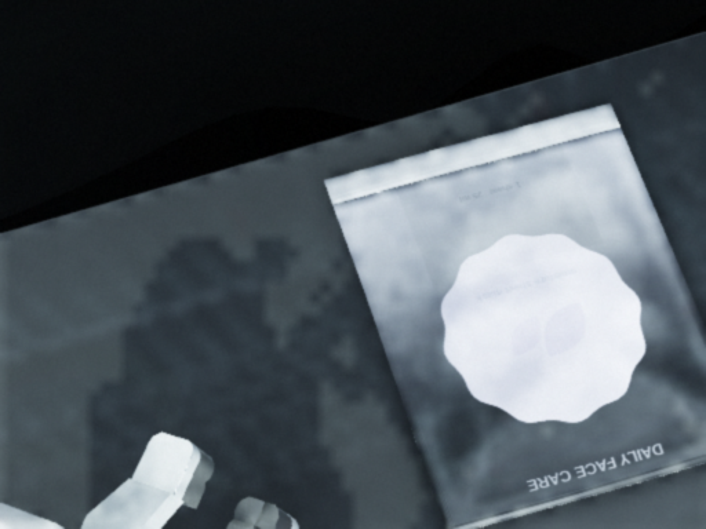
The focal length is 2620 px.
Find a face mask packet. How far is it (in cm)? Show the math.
Location: (513, 303)
Edges: (391, 372), (686, 284)
Apparent size = √((686 − 391)² + (372 − 284)²) = 308 px
True size ≈ 13.3 cm
Depth = focal length × true size / apparent size = 2620 × 13.3 / 308 = 113.1 cm
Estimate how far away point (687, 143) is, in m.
1.15
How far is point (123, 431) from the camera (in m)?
1.08
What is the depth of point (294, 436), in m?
1.08
